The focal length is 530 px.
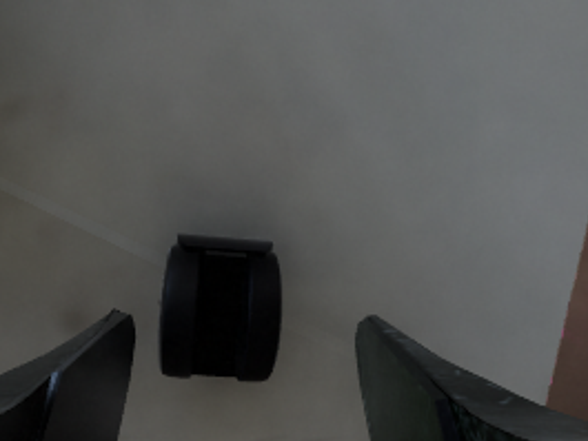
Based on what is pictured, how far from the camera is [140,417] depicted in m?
0.219

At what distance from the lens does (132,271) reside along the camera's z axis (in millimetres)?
197

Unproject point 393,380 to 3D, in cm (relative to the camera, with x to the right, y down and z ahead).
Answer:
(2.0, 3.4, 11.3)

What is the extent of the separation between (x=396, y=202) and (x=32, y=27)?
0.451 ft

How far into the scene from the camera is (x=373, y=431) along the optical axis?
5.14 inches

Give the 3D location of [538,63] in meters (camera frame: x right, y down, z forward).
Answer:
(0.077, -0.050, 0.188)

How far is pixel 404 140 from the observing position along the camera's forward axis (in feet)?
0.627

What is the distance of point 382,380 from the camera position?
0.122m

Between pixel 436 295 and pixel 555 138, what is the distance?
0.069 meters

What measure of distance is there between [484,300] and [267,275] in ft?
0.339

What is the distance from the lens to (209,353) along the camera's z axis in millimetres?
167

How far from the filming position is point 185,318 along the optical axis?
0.143m

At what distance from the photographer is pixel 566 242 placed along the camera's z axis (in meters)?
0.210

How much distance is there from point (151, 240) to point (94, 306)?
3.8cm

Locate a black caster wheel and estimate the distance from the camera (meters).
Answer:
(216, 280), 0.154 meters
